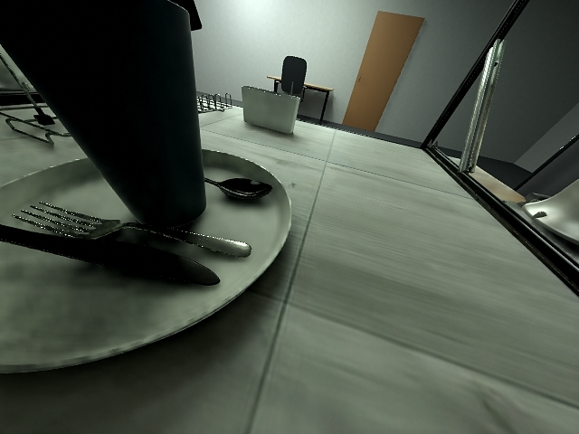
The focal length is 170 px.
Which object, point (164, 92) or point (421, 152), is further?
point (421, 152)

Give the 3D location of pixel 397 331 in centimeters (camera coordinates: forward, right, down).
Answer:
(12.7, 8.1, 8.6)

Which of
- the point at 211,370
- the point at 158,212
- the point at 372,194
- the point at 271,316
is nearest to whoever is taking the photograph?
the point at 211,370

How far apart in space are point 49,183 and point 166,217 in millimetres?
137

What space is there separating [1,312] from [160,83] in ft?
0.532

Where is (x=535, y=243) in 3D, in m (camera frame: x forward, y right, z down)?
(0.227, 0.328, 0.036)

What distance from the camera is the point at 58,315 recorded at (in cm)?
10.2

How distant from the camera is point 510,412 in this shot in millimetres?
103

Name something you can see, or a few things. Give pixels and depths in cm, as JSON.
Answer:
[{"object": "black spoon", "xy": [251, 186], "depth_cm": 22.7}, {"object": "wire dish rack", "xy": [42, 118], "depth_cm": 27.6}, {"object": "black utensil", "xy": [157, 260], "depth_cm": 12.9}, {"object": "silver utensil", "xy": [210, 243], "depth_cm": 14.9}, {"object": "white cutlery holder", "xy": [262, 111], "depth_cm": 45.4}]

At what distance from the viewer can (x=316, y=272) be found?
0.507ft

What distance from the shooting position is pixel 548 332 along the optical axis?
0.145m

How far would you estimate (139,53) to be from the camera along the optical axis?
0.083m

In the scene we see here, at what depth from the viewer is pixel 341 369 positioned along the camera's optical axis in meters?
0.106

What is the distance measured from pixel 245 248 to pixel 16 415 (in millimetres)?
130

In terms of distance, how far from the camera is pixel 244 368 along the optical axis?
0.099m

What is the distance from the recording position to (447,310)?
14.6 cm

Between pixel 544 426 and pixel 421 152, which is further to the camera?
pixel 421 152

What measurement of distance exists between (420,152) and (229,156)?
0.585 metres
